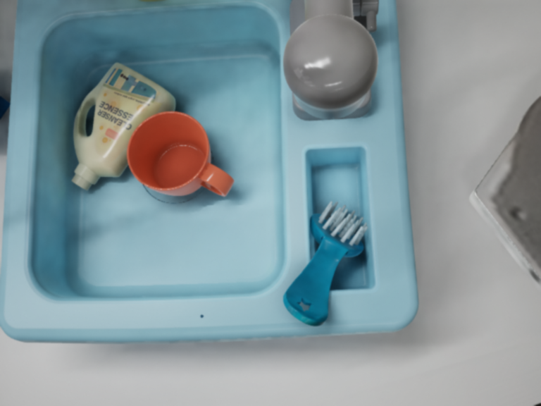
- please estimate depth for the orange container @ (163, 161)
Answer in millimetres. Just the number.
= 483
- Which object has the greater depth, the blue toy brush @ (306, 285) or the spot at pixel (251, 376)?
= spot at pixel (251, 376)
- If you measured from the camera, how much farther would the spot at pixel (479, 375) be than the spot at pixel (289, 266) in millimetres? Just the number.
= 65
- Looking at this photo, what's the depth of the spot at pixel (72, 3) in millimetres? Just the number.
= 455
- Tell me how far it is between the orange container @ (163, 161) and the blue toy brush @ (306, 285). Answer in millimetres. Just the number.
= 162
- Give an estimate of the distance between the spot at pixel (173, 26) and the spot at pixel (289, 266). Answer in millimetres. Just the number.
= 199
